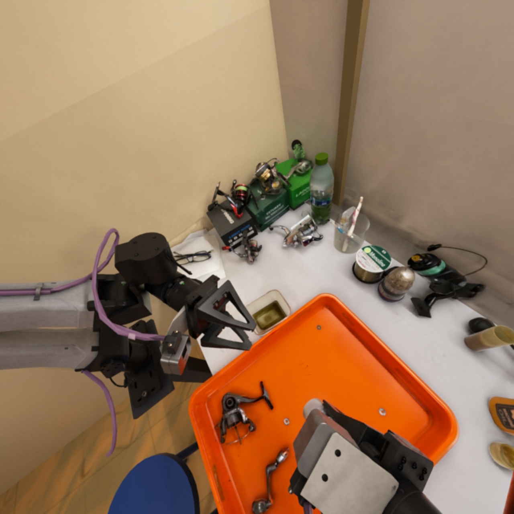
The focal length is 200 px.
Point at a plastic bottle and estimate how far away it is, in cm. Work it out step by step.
Location: (318, 202)
Edge pixels: (310, 193), (332, 193)
Apparent span = 332 - 310 = 22 px
Physical span ~ 6.0 cm
Depth = focal length * physical span / apparent span = 200 * 6.0 / 22 = 54.5 cm
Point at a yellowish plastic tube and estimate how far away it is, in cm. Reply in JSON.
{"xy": [477, 341], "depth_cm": 36.2}
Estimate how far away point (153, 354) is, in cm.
49.6
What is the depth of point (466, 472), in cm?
30.9
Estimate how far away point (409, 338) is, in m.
0.419
